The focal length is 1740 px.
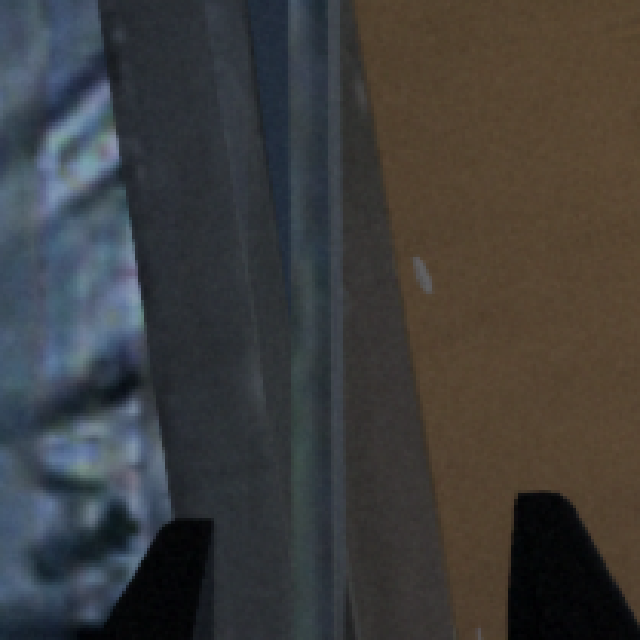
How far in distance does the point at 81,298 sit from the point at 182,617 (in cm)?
3.7

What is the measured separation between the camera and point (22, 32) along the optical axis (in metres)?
0.13

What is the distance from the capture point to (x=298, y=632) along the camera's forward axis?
0.347ft

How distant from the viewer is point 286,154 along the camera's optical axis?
0.13 meters

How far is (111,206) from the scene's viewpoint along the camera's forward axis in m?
0.13

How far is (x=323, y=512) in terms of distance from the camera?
106 millimetres

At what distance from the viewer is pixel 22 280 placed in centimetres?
13.3

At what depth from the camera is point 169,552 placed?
11.0 cm

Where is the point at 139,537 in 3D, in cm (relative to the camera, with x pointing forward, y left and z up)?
(13.2, 1.3, -1.6)

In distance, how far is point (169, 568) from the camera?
10.8 cm

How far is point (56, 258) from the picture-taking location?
0.13 meters

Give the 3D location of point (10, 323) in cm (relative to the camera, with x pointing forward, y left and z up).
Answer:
(13.3, 2.3, 0.0)

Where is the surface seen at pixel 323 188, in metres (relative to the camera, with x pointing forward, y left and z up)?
(0.106, 0.000, 0.008)
